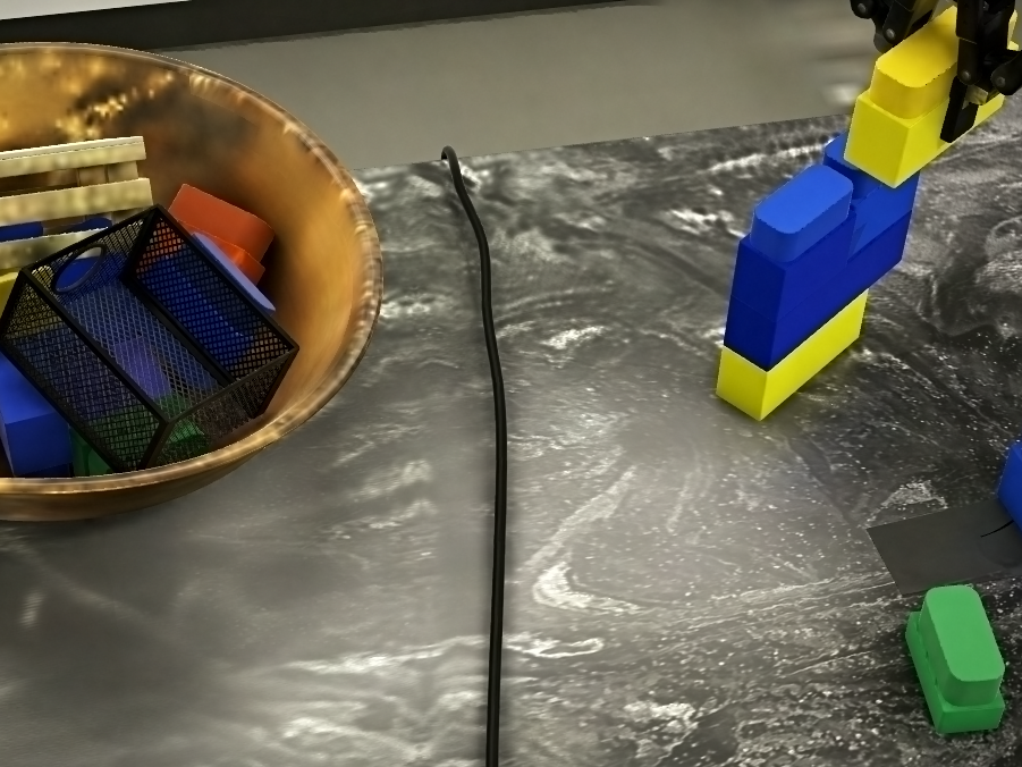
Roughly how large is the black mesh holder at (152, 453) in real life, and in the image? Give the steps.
Physical span ≈ 12.7 cm
Edge pixels: (57, 251), (229, 432)
Apparent span = √((229 - 57)² + (432 - 251)²) = 250 px
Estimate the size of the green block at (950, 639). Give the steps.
Physical span ≈ 7.3 cm
Edge pixels: (933, 587), (980, 729)
Apparent span = √((980 - 933)² + (729 - 587)²) = 150 px
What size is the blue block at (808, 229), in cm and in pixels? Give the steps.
Physical span ≈ 8.0 cm
Edge pixels: (731, 291), (851, 196)
Apparent span = √((851 - 731)² + (291 - 196)²) = 153 px
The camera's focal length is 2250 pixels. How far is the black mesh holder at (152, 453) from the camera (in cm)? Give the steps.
Distance from the camera = focal length × physical span / apparent span = 2250 × 12.7 / 250 = 114.3 cm
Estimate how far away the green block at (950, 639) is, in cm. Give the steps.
Distance from the camera = focal length × physical span / apparent span = 2250 × 7.3 / 150 = 109.5 cm
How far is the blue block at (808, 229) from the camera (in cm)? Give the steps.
Distance from the camera = focal length × physical span / apparent span = 2250 × 8.0 / 153 = 117.6 cm
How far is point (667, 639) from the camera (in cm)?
113.8
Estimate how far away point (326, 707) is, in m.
1.10
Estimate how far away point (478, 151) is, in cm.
293.3
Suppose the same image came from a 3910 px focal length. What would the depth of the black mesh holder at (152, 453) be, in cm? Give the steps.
Distance from the camera = focal length × physical span / apparent span = 3910 × 12.7 / 250 = 198.6 cm
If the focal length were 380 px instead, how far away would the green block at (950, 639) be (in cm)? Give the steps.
Distance from the camera = focal length × physical span / apparent span = 380 × 7.3 / 150 = 18.5 cm
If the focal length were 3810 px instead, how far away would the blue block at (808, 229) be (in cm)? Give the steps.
Distance from the camera = focal length × physical span / apparent span = 3810 × 8.0 / 153 = 199.2 cm
